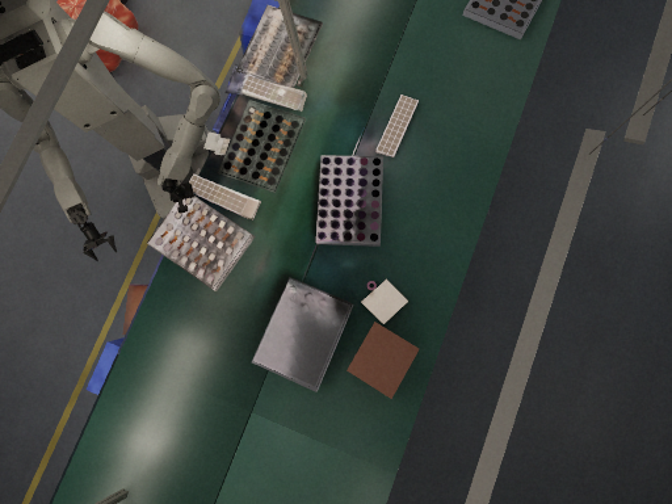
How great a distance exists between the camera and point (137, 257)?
3.19 metres

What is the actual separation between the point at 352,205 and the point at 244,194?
0.55m

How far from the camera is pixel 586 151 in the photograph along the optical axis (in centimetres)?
127.0

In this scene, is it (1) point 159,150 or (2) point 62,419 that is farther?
(2) point 62,419

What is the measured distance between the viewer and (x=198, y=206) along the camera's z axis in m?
2.39

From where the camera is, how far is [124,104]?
2.06 metres

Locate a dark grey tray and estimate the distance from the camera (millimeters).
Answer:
(267, 162), 2444 millimeters

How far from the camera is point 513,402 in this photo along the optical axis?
1.16 m

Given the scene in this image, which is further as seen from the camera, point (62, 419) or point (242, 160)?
point (62, 419)

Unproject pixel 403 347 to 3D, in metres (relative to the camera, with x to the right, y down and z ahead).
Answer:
(0.292, 0.411, 2.064)

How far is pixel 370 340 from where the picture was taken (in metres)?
2.08

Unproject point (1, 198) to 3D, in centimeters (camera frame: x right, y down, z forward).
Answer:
(-92.9, -14.8, 133.1)

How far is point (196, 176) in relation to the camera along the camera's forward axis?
2.46 metres

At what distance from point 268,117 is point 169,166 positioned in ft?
2.19

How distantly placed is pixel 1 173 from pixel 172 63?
75.5 centimetres

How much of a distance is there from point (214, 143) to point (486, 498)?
2016 mm

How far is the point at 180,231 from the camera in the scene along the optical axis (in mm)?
2369

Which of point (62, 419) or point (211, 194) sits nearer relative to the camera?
point (211, 194)
